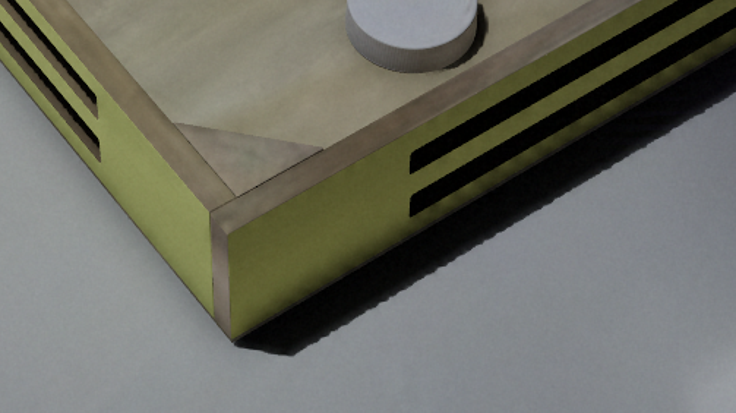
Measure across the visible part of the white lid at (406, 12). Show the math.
True span ≈ 3.9 cm
Edge pixels: (345, 12), (477, 12)
Apparent span = 477 − 345 = 132 px
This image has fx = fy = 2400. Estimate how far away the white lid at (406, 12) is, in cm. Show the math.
Depth = focal length × true span / apparent span = 2400 × 3.9 / 132 = 70.9 cm
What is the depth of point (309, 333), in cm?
65.9
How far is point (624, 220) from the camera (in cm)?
68.7
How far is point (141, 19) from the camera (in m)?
0.73
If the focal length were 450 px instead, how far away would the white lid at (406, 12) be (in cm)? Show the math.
Depth = focal length × true span / apparent span = 450 × 3.9 / 132 = 13.3 cm
